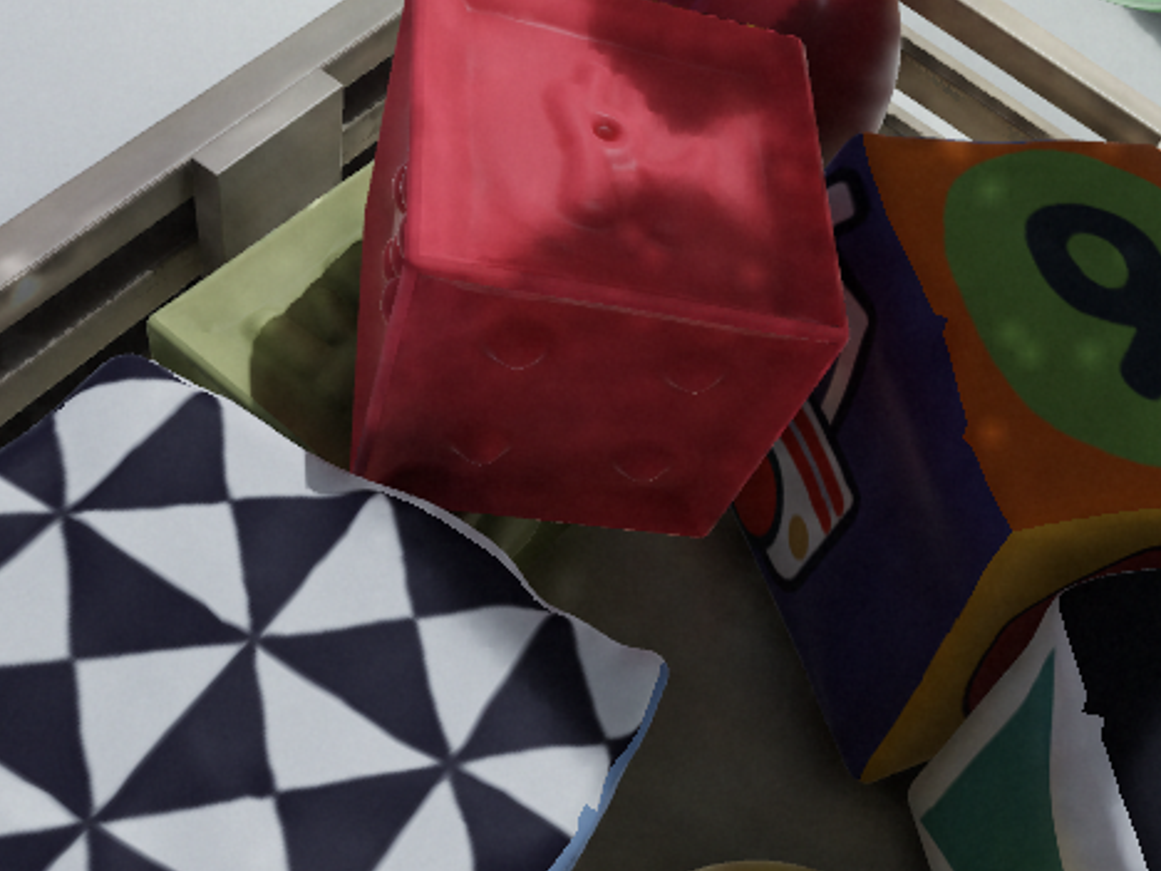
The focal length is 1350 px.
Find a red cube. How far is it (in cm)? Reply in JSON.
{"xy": [656, 259], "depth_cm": 16.6}
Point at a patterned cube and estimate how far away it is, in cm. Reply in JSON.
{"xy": [197, 772], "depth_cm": 14.3}
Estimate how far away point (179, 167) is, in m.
0.22
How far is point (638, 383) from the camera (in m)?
0.18
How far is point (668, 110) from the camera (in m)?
0.18
